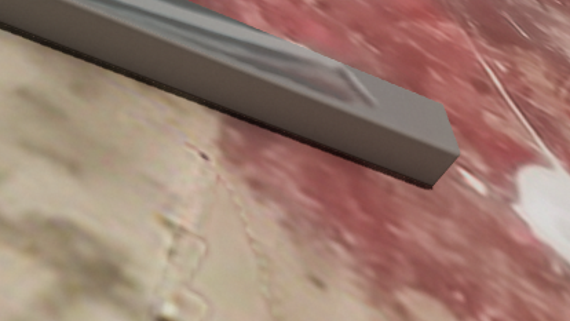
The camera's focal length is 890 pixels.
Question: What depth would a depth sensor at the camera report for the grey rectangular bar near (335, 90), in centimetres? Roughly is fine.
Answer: 11cm

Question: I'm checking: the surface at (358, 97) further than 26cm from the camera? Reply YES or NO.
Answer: NO

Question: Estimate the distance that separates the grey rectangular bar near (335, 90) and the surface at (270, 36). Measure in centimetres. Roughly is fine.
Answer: 1cm

